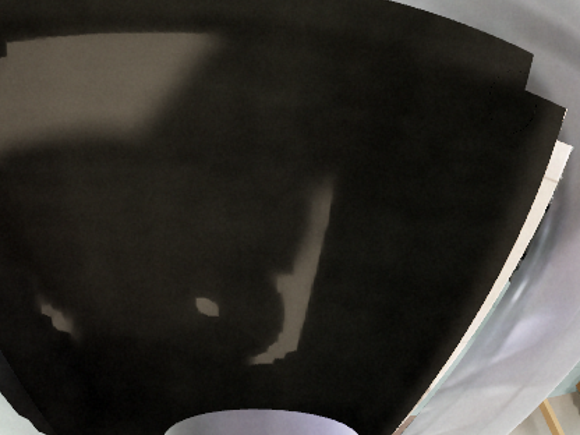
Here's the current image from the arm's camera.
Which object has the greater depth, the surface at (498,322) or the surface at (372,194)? the surface at (372,194)
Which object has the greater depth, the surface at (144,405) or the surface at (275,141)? the surface at (144,405)
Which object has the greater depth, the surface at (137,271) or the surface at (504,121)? the surface at (137,271)
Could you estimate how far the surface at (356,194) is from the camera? 193mm
